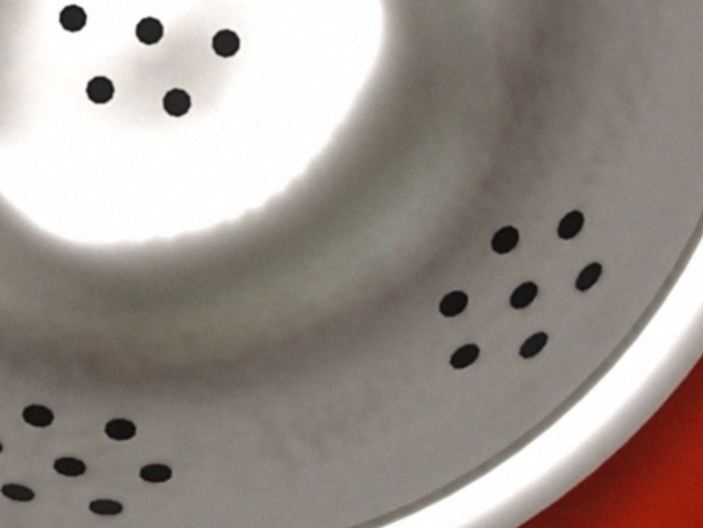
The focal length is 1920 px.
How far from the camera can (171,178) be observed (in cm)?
17.1

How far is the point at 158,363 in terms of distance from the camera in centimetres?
16.4

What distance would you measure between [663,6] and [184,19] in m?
0.043

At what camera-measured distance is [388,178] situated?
6.71 inches

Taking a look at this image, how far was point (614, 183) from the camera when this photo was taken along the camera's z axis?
0.157 meters

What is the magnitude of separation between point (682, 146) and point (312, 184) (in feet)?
0.117

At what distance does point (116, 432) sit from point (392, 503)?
1.12 inches

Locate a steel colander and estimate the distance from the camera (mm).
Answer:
(314, 39), 174 mm

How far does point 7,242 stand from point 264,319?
0.024m

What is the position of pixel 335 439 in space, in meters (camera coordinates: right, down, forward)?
(-0.001, 0.014, 0.155)

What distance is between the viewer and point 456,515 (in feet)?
0.455

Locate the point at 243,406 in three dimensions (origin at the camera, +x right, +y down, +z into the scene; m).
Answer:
(-0.009, 0.012, 0.161)

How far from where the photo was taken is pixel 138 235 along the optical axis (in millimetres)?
170

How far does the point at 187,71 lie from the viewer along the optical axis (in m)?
0.172

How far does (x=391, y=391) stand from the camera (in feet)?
0.518
